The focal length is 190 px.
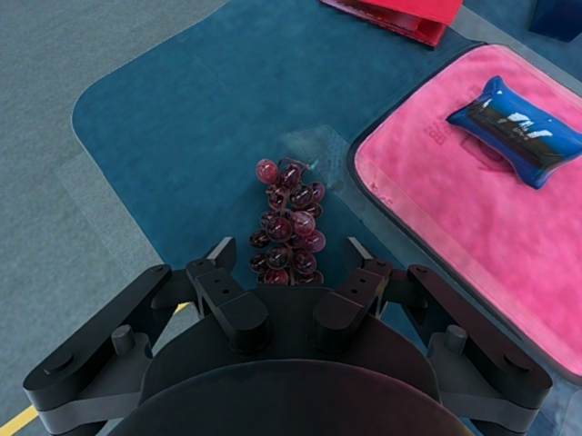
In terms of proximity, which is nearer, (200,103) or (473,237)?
(473,237)

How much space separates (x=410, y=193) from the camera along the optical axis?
7.50 inches

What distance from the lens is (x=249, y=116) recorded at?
0.222 m

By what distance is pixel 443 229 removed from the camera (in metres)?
0.182

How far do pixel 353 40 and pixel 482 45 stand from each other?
6.44 inches

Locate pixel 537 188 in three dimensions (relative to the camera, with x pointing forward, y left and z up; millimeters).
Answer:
(193, -256, 31)

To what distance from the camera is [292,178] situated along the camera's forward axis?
0.535 feet

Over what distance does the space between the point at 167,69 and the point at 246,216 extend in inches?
8.82

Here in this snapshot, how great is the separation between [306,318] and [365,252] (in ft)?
0.223

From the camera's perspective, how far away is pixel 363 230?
0.190 meters

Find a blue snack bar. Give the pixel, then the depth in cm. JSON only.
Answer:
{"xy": [514, 114], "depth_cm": 17.5}

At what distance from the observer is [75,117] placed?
0.721ft

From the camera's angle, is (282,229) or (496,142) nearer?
(282,229)

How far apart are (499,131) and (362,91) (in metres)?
0.146

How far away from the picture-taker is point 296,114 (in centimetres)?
22.3

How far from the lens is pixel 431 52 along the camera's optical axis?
24.8cm

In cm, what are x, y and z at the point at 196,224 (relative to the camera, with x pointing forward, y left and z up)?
(19.0, 9.6, -0.7)

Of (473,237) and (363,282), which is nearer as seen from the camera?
(363,282)
